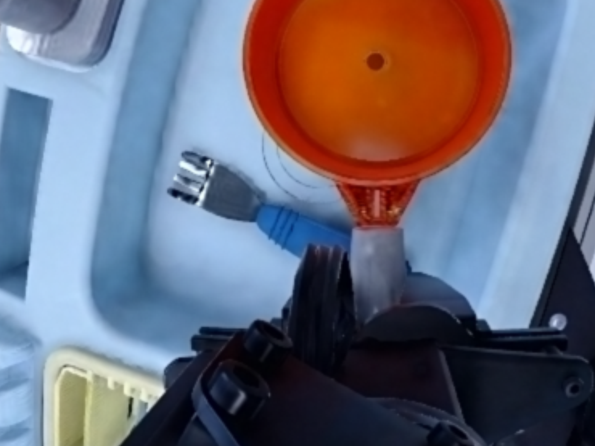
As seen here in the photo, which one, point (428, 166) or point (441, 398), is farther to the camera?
point (428, 166)

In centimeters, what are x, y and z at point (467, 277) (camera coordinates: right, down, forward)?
(7.7, 2.5, 23.0)

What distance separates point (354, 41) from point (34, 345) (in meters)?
0.203

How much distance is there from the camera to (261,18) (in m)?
0.174

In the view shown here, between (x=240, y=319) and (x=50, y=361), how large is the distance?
0.099 m

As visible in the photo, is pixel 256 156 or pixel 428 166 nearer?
pixel 428 166

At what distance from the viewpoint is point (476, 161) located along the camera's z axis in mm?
250

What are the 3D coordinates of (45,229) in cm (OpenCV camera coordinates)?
(-11.5, 0.3, 22.1)

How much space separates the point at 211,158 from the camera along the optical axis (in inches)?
10.63

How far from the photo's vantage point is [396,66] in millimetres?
189

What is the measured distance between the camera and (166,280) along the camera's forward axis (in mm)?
279

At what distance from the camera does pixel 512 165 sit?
20.8cm

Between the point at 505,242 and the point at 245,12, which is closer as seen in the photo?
the point at 505,242

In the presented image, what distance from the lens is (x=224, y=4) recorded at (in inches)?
10.03

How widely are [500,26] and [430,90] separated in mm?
39

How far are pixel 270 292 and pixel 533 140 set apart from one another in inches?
6.07

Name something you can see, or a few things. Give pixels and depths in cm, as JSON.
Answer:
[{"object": "orange pan", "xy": [398, 71], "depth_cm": 18.9}, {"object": "blue handled fork", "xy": [298, 229], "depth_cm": 25.4}]

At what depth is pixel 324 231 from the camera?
0.253 m
